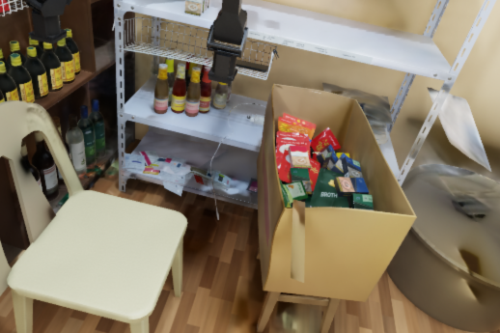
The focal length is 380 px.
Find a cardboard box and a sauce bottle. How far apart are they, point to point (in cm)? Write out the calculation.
Cardboard box: at (344, 271), depth: about 97.9 cm
Sauce bottle: at (190, 98), depth: about 157.4 cm
Gap in the image plane: about 69.0 cm
Depth gap = 157.4 - 97.9 = 59.5 cm
Distance = sqrt(gap in the image plane^2 + depth gap^2) = sqrt(69.0^2 + 59.5^2) = 91.1 cm
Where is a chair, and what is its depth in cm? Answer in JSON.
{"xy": [130, 247], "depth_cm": 108.5}
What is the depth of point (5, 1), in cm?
111.3
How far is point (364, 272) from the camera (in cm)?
97.8
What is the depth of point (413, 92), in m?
1.74
